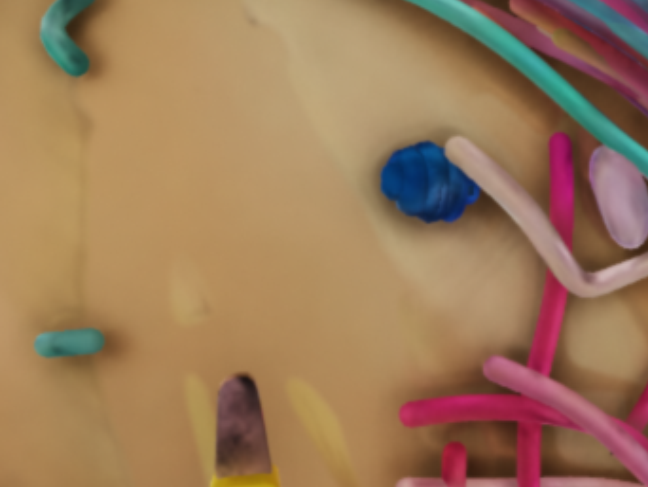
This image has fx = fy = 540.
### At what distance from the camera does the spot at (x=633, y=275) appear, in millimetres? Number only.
143

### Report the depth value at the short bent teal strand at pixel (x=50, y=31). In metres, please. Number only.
0.120

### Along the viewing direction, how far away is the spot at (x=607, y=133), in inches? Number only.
5.2

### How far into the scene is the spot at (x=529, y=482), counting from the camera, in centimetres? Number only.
13.0

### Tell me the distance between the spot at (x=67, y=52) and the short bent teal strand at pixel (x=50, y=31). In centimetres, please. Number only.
0.8

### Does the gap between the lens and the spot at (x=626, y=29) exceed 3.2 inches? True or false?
true

